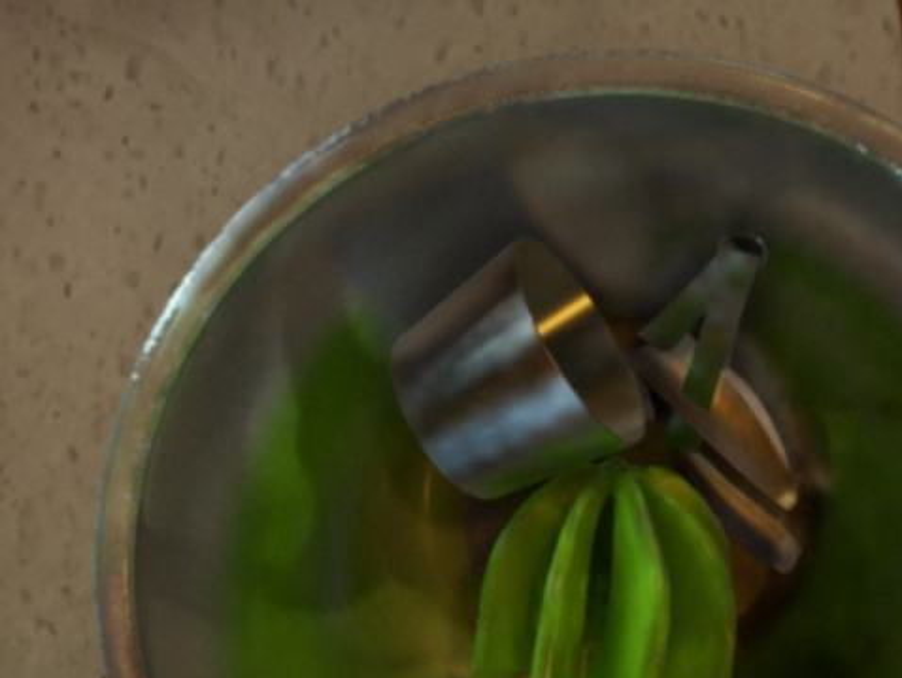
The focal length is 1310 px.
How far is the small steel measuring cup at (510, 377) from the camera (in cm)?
27.3
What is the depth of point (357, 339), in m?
0.29
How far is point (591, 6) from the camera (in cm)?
30.0
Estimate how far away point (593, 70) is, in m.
0.23
